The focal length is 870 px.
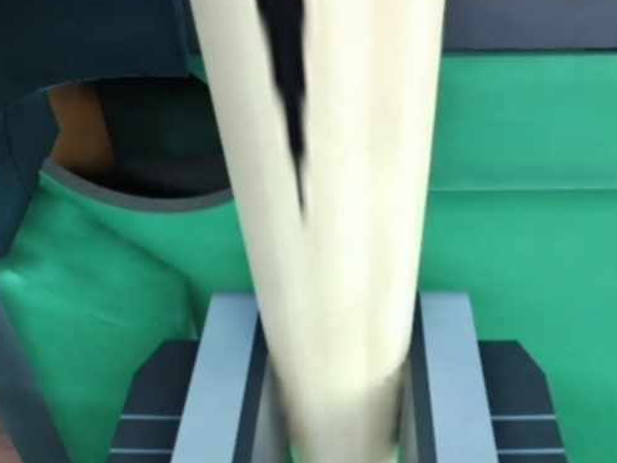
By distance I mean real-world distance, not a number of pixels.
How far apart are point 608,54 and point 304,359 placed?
0.134ft

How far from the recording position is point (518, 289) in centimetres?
12.7

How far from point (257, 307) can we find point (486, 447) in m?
0.028

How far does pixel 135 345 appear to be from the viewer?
117 mm

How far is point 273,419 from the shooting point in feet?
0.290

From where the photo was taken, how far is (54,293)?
10.9 centimetres

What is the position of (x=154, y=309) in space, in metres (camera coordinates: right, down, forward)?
(-0.021, 0.011, 0.119)

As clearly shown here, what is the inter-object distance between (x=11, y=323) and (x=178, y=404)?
0.128 feet

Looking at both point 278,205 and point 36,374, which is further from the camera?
point 36,374

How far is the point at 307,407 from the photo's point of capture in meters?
0.085

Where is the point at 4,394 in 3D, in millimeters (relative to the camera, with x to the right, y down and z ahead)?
(-43, 23, 126)

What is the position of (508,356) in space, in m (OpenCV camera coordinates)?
(0.020, 0.013, 0.087)

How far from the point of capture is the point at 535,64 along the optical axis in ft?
0.273

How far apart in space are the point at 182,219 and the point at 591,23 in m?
0.062

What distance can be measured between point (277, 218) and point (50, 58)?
0.036m

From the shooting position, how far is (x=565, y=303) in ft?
0.424

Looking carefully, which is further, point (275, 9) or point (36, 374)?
point (36, 374)

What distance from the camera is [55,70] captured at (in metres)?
0.085

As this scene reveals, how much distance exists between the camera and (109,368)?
119 mm

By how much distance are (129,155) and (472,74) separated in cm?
8.9
